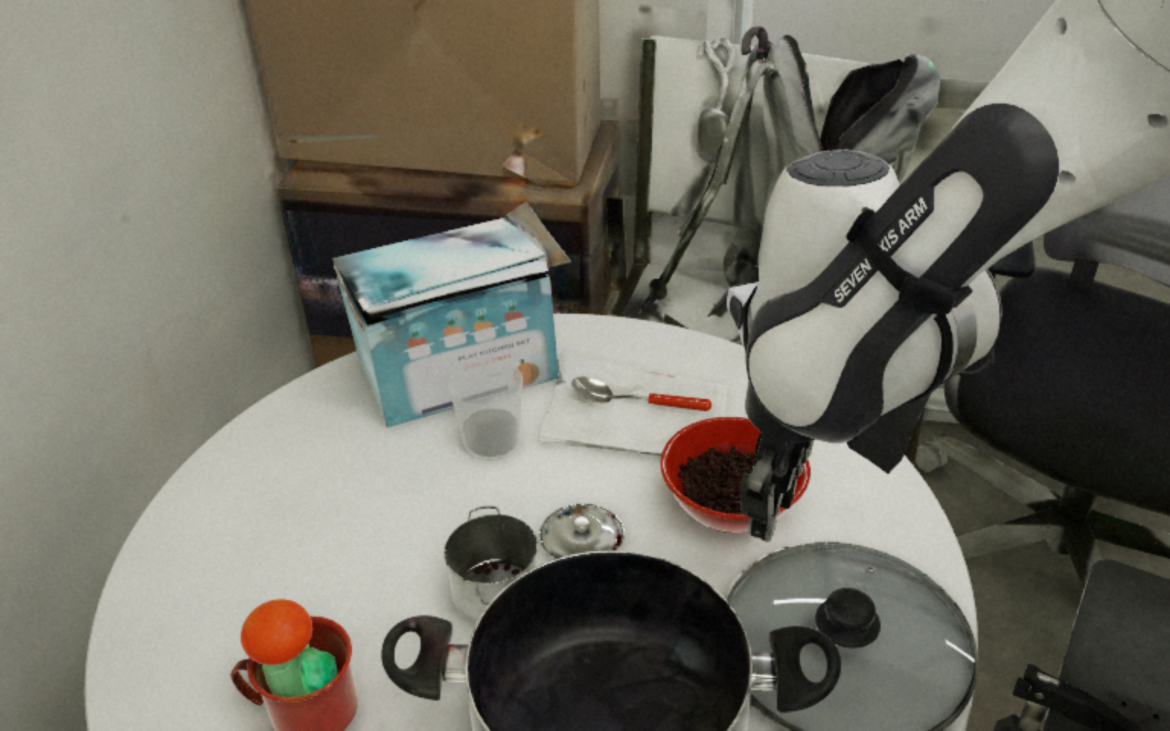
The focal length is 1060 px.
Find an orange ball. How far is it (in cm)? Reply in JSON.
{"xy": [259, 635], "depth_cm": 91.7}
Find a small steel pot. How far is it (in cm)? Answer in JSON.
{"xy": [460, 561], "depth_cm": 110.4}
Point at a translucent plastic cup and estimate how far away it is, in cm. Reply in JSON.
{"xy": [476, 389], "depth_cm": 128.1}
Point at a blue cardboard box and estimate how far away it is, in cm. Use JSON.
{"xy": [494, 308], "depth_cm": 127.1}
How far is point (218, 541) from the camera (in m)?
1.17
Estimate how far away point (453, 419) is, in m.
1.32
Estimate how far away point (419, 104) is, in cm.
170.6
